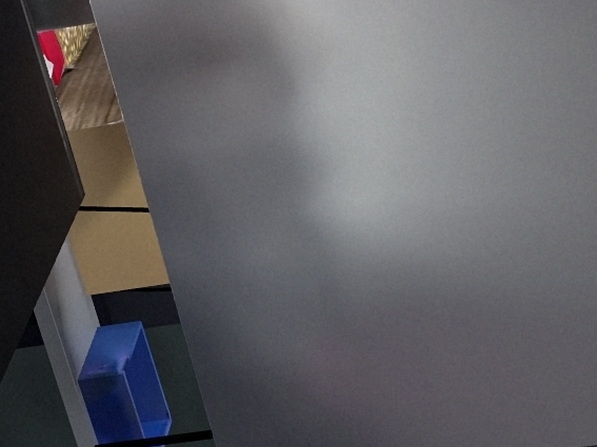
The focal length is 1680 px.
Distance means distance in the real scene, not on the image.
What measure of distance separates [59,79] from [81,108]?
139 mm

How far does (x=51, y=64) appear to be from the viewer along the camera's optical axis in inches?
116.68

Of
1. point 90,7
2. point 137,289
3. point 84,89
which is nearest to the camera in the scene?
point 90,7

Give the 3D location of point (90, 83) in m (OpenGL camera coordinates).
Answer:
(-0.378, 0.254, -3.034)

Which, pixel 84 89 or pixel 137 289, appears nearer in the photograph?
pixel 84 89

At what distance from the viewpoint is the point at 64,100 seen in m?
2.996

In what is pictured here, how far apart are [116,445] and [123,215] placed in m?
0.407

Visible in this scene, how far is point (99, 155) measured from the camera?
290.2cm

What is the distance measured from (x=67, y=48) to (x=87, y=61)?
0.045 m

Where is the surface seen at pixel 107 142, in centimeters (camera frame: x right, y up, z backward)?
(-32.9, 14.0, -288.8)

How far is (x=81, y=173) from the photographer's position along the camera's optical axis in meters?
2.922

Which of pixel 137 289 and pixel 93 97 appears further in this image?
pixel 137 289

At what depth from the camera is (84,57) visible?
3142 mm

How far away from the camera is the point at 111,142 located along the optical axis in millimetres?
2888

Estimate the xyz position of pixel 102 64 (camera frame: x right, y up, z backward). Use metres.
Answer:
(-0.362, 0.294, -3.095)

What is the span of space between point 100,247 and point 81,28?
0.456 metres

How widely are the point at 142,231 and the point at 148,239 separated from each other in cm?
1.8

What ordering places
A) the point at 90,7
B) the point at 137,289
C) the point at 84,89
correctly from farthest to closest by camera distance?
the point at 137,289
the point at 84,89
the point at 90,7

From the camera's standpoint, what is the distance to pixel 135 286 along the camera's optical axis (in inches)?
119.23

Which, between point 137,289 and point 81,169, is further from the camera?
point 137,289

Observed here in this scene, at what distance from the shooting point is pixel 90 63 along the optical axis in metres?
3.112

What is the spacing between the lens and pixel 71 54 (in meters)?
3.140

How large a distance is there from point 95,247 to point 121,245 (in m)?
0.048
